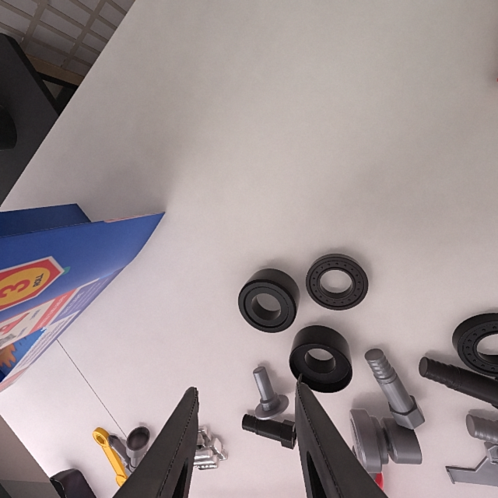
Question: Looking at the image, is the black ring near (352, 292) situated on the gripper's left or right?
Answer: Right.

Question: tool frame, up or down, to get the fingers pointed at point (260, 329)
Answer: Down.

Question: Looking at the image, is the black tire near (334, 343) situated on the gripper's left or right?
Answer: Right.

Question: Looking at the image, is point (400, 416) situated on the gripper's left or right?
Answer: Right.

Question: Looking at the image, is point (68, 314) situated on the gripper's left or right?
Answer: Left.

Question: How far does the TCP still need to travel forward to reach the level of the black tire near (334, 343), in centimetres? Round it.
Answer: 6 centimetres.

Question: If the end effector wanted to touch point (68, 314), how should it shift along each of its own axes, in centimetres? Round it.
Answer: Left by 20 centimetres / down by 7 centimetres / forward by 14 centimetres.

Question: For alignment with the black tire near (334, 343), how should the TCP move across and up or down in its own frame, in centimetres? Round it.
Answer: Right by 6 centimetres / down by 4 centimetres.

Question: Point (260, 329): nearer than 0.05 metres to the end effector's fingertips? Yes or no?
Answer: No.

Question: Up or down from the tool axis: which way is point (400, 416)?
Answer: Down.

